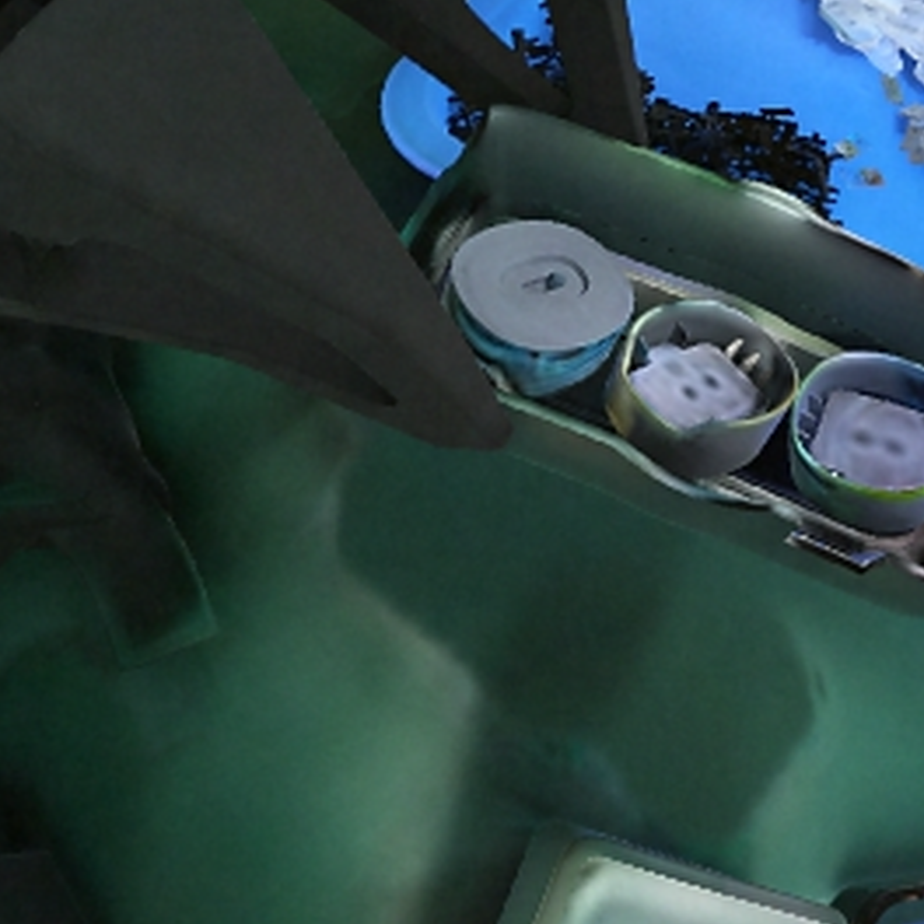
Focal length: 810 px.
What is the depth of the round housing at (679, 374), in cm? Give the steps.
True size ≈ 2.5 cm
Edges: (626, 339), (769, 434)
Size in pixels = √((769 − 626)² + (434 − 339)²) = 172 px
Distance = focal length × true size / size in pixels = 810 × 2.5 / 172 = 11.8 cm
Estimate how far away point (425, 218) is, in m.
0.13
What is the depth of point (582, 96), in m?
0.11
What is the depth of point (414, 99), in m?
0.18
